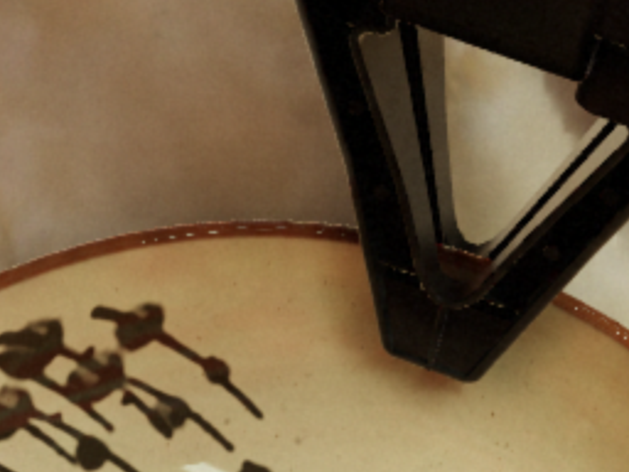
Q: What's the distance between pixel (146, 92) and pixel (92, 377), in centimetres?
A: around 5.7 cm
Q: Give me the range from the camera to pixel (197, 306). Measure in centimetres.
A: around 70.7 cm
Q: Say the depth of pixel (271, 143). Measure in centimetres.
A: around 74.3 cm
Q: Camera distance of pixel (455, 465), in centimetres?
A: around 71.1 cm
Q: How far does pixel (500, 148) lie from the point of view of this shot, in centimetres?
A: around 74.4 cm
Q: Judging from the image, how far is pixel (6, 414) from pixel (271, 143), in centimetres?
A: around 6.6 cm
